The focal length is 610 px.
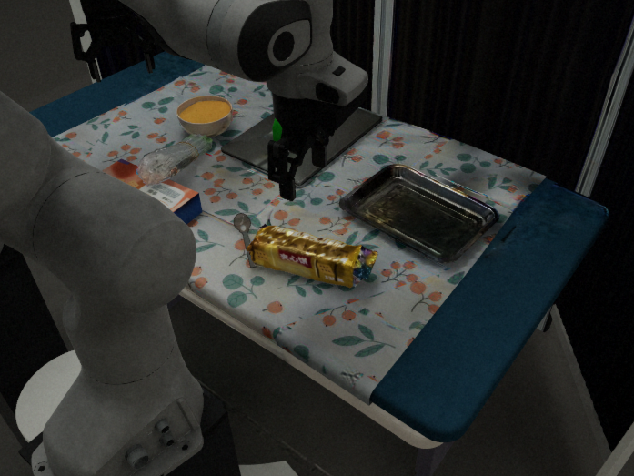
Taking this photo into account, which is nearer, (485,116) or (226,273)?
(226,273)

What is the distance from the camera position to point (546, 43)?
4.239ft

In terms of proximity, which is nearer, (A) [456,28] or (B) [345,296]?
(B) [345,296]

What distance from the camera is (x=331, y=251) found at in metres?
0.99

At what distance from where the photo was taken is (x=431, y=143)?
1.31 meters

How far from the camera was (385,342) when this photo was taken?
0.92 meters

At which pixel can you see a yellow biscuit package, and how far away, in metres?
(357,266), 0.970 metres

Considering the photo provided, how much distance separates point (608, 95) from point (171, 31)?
3.360 feet

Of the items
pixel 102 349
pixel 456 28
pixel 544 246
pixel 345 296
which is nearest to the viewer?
pixel 102 349

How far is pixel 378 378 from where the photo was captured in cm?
87.4

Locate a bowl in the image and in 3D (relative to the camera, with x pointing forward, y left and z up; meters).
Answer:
(203, 128), at (1.292, 0.238, 0.229)

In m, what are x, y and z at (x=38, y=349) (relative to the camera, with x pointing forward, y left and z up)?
(1.215, 0.539, -0.215)

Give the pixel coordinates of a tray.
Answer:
[421,217]

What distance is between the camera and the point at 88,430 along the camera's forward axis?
725mm

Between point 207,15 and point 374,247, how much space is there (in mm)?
535

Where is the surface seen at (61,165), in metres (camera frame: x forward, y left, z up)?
(0.587, 0.241, 0.069)

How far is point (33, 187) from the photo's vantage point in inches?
19.48

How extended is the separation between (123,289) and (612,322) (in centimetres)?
121.8

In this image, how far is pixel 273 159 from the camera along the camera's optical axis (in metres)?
0.82

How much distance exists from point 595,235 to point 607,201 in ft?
1.22
